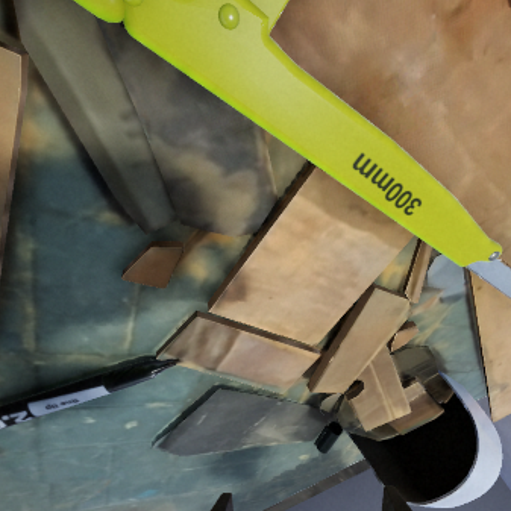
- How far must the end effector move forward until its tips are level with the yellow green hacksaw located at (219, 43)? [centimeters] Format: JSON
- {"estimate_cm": 3.7}
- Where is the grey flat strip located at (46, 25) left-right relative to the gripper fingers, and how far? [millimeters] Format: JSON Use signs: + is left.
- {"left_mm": 79}
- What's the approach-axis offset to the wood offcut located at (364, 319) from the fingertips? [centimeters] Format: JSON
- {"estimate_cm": 12.2}
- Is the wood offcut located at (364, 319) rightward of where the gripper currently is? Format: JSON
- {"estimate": true}
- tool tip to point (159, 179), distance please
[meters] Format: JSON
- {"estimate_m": 0.132}
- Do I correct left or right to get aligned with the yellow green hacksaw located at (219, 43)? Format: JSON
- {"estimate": "left"}
